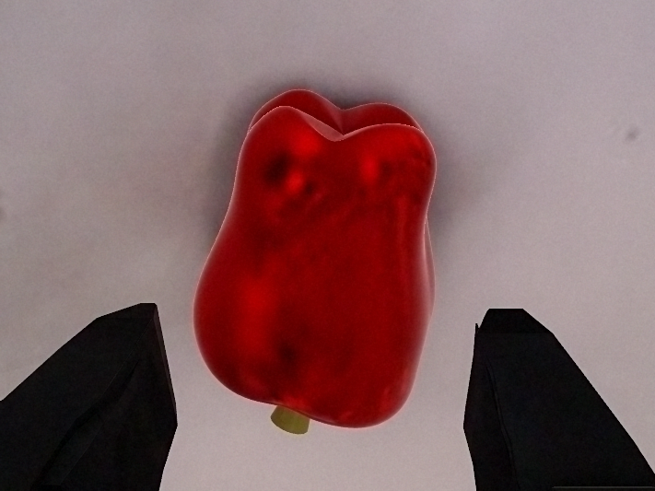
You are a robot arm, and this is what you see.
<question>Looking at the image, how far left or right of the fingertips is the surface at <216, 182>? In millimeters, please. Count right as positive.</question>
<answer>-25</answer>
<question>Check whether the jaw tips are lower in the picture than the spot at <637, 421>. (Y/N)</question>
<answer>N</answer>
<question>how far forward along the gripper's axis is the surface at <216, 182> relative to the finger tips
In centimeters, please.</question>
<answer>5.0</answer>
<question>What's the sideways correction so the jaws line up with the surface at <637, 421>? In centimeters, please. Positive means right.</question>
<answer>9.0</answer>
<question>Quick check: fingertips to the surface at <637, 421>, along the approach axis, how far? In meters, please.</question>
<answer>0.049</answer>
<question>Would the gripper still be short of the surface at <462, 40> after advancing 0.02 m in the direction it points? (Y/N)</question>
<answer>Y</answer>
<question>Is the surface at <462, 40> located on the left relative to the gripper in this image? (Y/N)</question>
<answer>N</answer>
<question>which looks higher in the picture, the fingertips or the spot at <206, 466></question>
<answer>the fingertips</answer>
